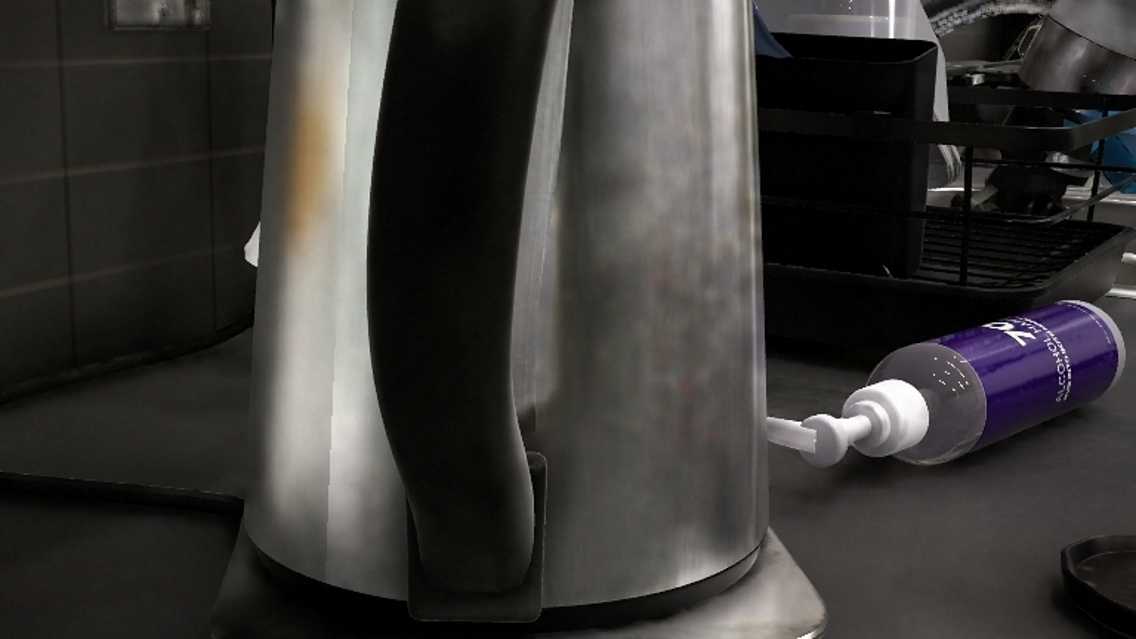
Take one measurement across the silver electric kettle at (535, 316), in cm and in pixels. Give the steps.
Physical span ≈ 13.8 cm
Opposite edges: (254, 316), (764, 316)
Span in pixels = 764 - 254 = 510 px
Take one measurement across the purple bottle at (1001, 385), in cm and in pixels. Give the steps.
Physical span ≈ 4.6 cm
Opposite edges: (981, 325), (1017, 433)
Span in pixels = √((1017 - 981)² + (433 - 325)²) = 114 px
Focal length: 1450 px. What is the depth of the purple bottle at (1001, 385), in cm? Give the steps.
Distance = focal length × physical span / span in pixels = 1450 × 4.6 / 114 = 58.5 cm
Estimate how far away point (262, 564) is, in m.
0.41
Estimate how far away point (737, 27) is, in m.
0.38
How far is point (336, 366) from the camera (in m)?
0.37
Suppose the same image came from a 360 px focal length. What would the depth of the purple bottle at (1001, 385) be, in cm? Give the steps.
Distance = focal length × physical span / span in pixels = 360 × 4.6 / 114 = 14.5 cm
